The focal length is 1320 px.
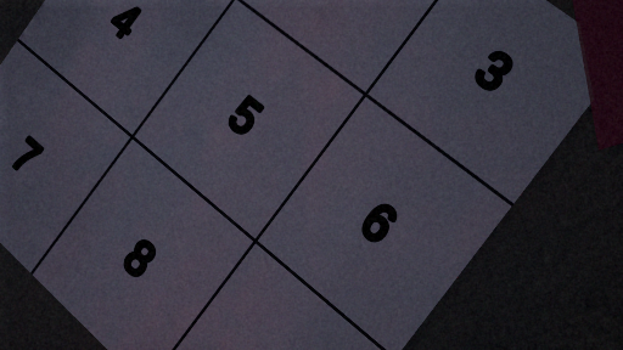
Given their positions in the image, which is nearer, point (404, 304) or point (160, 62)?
point (404, 304)

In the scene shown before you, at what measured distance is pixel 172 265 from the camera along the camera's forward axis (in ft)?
1.415

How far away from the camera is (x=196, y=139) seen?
1.433 ft

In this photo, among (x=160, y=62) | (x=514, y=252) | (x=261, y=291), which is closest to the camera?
(x=514, y=252)

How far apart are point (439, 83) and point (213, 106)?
7.7 centimetres

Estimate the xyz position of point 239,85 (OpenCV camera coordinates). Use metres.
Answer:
(-0.024, -0.029, 0.435)

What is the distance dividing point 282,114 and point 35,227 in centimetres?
9.7

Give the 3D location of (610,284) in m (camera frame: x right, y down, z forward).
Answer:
(0.086, 0.032, 0.381)

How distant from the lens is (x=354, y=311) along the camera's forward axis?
406 mm

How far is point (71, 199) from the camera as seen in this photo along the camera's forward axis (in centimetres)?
45.0

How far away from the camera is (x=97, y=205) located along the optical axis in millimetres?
445

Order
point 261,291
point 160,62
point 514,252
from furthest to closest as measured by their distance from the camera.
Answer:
point 160,62 > point 261,291 > point 514,252

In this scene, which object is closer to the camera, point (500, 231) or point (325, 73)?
point (500, 231)

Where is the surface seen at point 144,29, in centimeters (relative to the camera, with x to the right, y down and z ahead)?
(-5.7, -5.0, 45.2)

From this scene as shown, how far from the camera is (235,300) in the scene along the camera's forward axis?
421 mm

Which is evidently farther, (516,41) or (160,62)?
(160,62)

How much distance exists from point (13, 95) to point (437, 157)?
0.158 meters

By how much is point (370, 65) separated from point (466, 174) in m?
0.048

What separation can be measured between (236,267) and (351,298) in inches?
1.59

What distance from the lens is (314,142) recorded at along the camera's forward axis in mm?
421

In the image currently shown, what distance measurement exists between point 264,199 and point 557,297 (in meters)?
0.099

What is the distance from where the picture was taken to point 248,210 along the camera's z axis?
425 mm

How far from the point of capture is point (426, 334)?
39.8 cm
